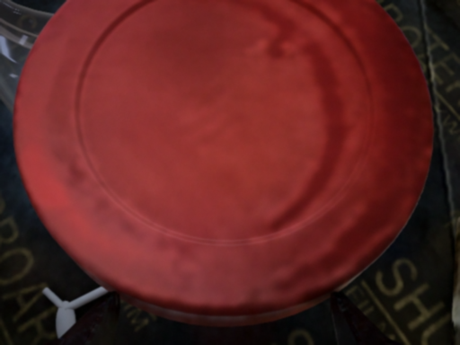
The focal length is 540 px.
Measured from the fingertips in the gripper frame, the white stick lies 0.112 m left, 0.144 m down and 0.181 m forward.
